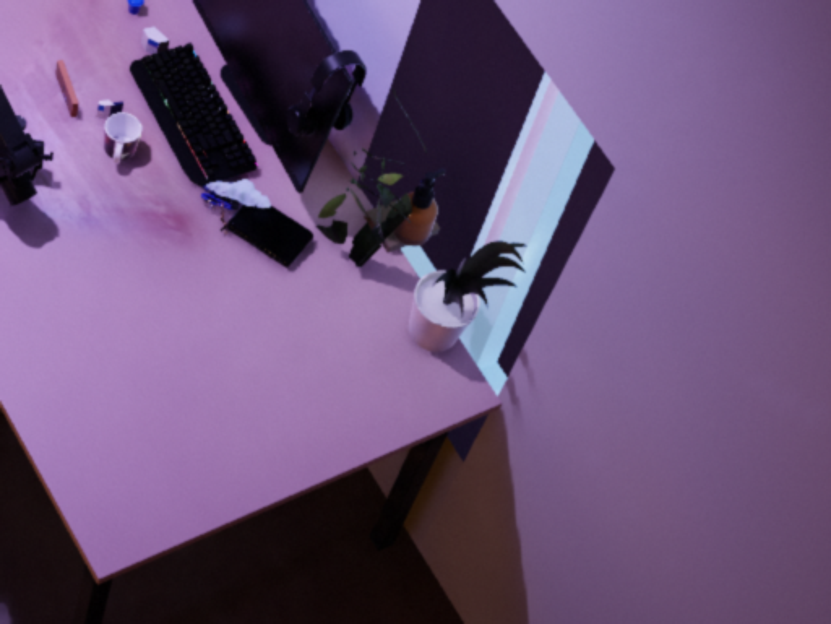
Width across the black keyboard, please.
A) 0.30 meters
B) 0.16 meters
B) 0.16 meters
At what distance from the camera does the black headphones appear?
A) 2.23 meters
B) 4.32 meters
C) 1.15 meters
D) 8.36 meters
B) 4.32 meters
